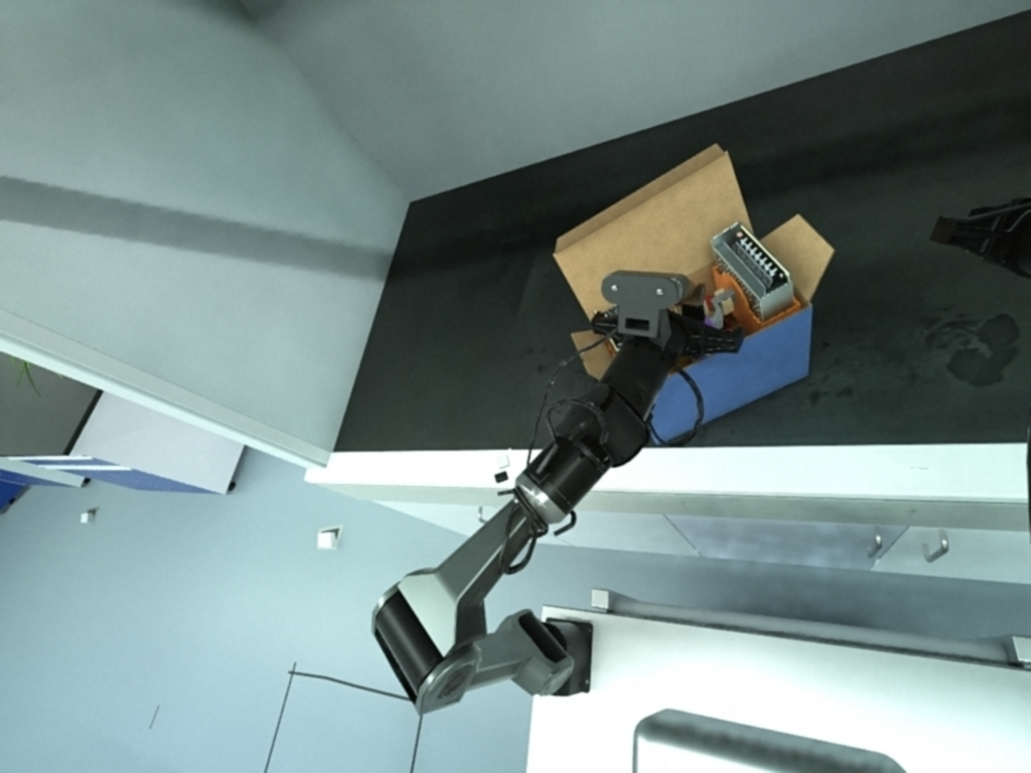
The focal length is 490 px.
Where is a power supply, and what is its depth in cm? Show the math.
Position in the image: (763, 275)
Edges: (721, 232), (786, 309)
Size in pixels = √((786 - 721)² + (309 - 232)²) = 101 px
True size ≈ 12.0 cm
Depth = focal length × true size / size in pixels = 490 × 12.0 / 101 = 58.2 cm
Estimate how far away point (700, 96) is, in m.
0.999
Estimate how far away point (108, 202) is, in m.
0.739
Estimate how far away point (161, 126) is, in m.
0.814
